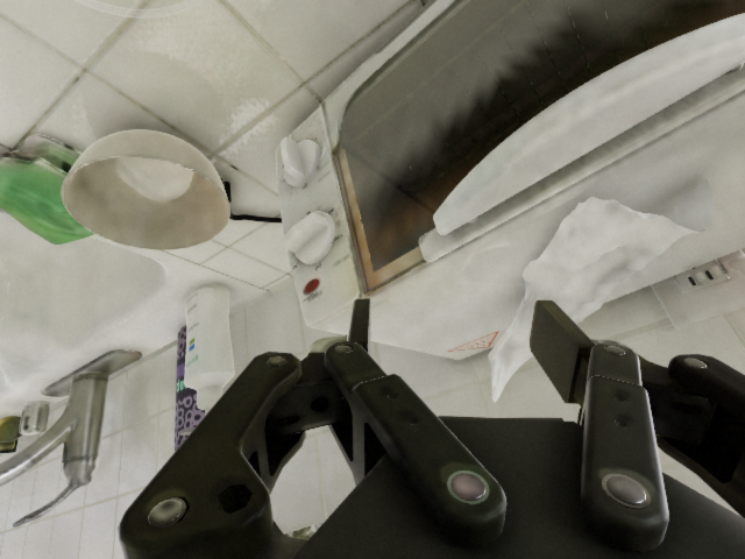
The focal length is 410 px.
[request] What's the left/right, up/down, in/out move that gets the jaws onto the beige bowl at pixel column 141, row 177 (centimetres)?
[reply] Left: 25.8cm / up: 2.9cm / forward: 23.7cm
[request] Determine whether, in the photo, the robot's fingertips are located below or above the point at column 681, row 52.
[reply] Below
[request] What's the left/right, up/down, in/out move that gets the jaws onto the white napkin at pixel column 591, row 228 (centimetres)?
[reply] Right: 7.9cm / up: 2.4cm / forward: 5.3cm
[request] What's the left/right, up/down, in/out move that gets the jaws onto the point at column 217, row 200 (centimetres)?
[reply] Left: 18.9cm / up: 0.7cm / forward: 23.7cm
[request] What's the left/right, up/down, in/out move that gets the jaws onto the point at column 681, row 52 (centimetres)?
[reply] Right: 7.9cm / up: 9.8cm / forward: 1.5cm
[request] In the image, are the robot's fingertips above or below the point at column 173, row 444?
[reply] Above
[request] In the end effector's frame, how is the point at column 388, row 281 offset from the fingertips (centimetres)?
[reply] Left: 2.4cm / down: 1.5cm / forward: 7.9cm
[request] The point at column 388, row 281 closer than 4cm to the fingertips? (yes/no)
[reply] No
